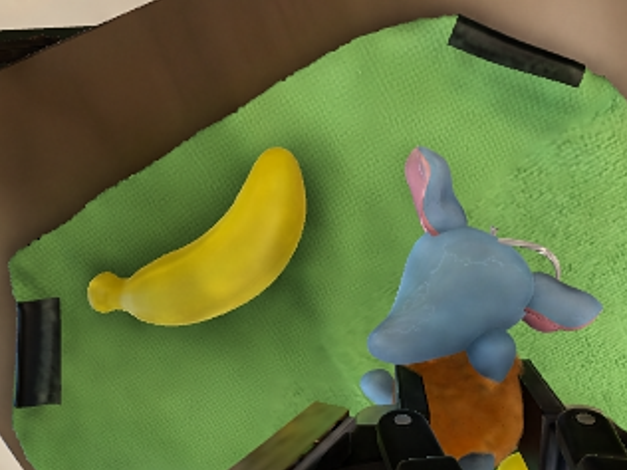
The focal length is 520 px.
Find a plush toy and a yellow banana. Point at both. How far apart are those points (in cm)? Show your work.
Plush toy: at (445, 330), depth ≈ 13.6 cm
Yellow banana: at (250, 256), depth ≈ 18.2 cm
Gap across the image ≈ 6.6 cm
Depth gap = 18.2 - 13.6 = 4.6 cm
Straight-line distance = √(gap across the image² + depth gap²) = √(6.6² + 4.6²) = 8.0 cm
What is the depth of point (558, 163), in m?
0.202
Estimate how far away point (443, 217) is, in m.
0.148
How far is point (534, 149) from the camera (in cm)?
20.1
